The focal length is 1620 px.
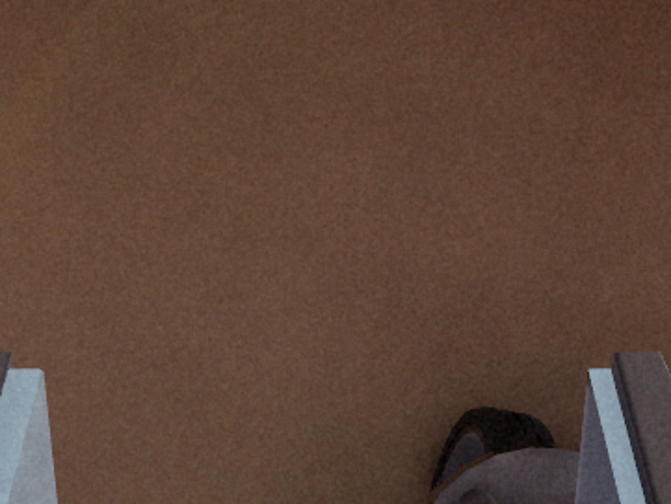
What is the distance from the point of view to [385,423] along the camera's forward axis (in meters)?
1.161

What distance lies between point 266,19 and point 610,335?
1.112 ft

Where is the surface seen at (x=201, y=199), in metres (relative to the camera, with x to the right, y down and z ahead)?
(-0.093, -0.036, 1.120)

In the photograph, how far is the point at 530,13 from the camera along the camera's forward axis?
114.3cm

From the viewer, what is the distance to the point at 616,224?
46.11 inches

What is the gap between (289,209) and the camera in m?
1.131

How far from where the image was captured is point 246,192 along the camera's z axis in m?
1.125

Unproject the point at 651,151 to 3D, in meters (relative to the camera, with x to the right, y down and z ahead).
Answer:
(0.228, -0.073, 1.169)

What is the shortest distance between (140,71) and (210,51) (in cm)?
5.0

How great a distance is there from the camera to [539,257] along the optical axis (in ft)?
3.822

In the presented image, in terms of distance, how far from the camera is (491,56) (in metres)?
1.142

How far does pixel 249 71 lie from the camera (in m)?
1.115

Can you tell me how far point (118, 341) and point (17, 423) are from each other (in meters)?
0.994

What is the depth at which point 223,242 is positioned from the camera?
1.126 m

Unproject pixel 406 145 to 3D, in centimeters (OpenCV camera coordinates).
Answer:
(5.0, -7.5, 113.9)

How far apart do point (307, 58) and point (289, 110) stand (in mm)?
38

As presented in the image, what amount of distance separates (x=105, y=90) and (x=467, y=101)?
25.4cm
